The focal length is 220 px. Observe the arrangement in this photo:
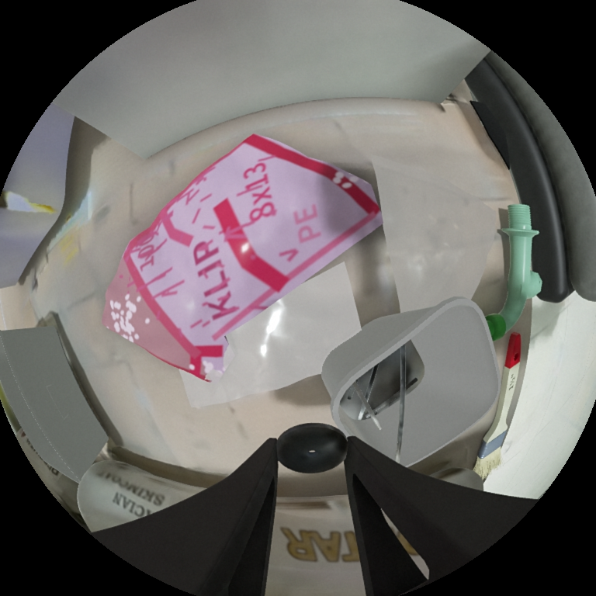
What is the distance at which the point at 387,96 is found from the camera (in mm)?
102

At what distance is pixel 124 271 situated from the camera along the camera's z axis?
4.48 inches

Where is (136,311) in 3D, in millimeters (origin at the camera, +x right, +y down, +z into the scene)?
(-106, 9, 115)

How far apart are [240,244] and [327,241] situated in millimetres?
43

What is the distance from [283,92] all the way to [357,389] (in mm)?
192

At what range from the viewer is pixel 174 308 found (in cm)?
11.2

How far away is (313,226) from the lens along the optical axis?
10.4 centimetres

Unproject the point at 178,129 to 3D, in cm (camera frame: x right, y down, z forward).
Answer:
(-8.0, -11.2, 9.8)

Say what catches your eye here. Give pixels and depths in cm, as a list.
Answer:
- metal pin (400, 438): 9.5 cm
- paintbrush (493, 434): 13.0 cm
- black oval disc (323, 439): 6.3 cm
- light green plastic tap (524, 290): 9.9 cm

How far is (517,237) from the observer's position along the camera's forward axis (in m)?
0.096

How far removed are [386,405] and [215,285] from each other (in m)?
0.136

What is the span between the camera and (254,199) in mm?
100

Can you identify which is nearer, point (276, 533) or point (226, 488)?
point (226, 488)

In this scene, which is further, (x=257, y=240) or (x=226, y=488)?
(x=257, y=240)

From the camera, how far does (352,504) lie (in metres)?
0.047

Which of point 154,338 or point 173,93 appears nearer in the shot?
point 173,93

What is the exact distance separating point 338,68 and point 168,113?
4.13 inches

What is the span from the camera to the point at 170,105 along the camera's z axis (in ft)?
0.240
